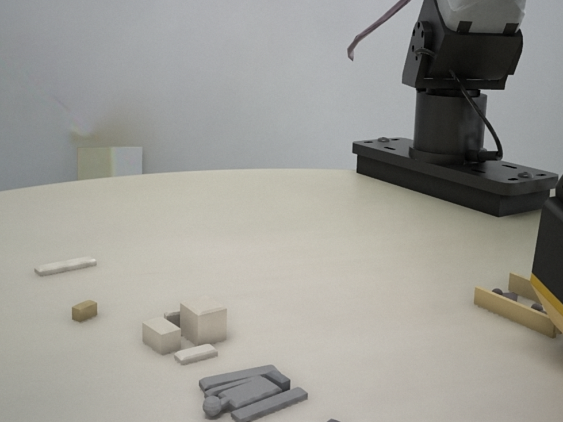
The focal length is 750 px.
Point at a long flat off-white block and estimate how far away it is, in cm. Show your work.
Pixel: (67, 267)
Edge pixels: (34, 271), (95, 259)
Size in pixels = sqrt((95 - 34)^2 + (271 - 259)^2) = 62 px
Actual size: about 3.5 cm
Depth = focal length * actual size / size in pixels = 750 * 3.5 / 62 = 42.3 cm
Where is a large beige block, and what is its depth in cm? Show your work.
Pixel: (207, 314)
Edge pixels: (179, 320), (226, 320)
Size in pixels = 226 - 179 = 47 px
Actual size: about 2.4 cm
Depth = focal length * actual size / size in pixels = 750 * 2.4 / 47 = 38.3 cm
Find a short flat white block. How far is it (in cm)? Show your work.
Pixel: (202, 349)
Edge pixels: (175, 358), (215, 348)
Size in pixels = sqrt((215 - 175)^2 + (358 - 348)^2) = 41 px
Actual size: about 1.8 cm
Depth = focal length * actual size / size in pixels = 750 * 1.8 / 41 = 32.9 cm
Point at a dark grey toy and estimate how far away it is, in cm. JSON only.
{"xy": [250, 402], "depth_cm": 29.9}
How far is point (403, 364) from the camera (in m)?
0.344
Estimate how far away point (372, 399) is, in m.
0.313
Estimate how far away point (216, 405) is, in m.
0.292
